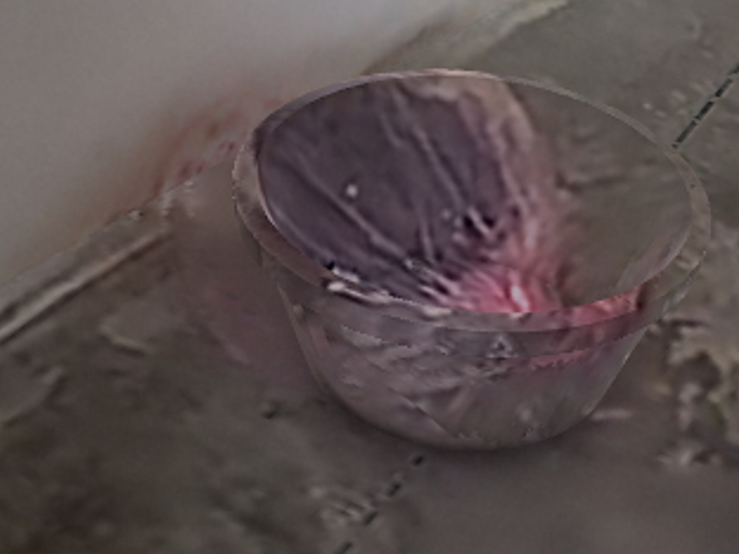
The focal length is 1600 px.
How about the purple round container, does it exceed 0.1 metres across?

Yes.

